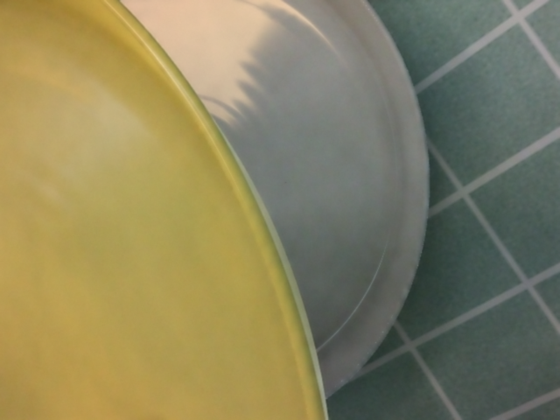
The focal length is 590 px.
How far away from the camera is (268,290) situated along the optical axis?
92mm

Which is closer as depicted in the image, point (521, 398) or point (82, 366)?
point (82, 366)

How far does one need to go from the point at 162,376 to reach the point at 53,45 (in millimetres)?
65

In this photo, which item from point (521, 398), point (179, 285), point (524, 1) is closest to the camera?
point (179, 285)

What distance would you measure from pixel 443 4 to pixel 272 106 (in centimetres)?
7.0

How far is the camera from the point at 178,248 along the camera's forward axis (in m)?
0.102

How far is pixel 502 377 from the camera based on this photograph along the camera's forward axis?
22.2cm

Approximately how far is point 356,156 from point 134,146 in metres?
0.113

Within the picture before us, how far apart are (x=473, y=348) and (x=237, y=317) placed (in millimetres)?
154

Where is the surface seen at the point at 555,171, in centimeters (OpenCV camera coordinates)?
(9.5, -1.3, 20.4)

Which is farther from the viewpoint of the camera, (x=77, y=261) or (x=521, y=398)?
(x=521, y=398)

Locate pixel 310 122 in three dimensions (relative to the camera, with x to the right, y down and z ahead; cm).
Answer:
(1.1, -3.1, 21.0)

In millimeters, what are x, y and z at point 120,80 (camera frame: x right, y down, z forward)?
(-28, -23, 104)

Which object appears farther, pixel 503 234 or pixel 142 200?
pixel 503 234

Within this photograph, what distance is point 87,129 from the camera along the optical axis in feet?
0.362

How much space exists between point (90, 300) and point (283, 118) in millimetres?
117

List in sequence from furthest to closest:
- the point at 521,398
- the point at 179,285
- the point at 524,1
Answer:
the point at 521,398
the point at 524,1
the point at 179,285

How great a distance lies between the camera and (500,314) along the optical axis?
0.218m

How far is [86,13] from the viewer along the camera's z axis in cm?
10.0

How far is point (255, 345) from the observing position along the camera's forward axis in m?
0.095

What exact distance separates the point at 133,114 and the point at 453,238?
14.9 cm

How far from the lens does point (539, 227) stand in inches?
8.23

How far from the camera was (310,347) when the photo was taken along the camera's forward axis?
71 millimetres
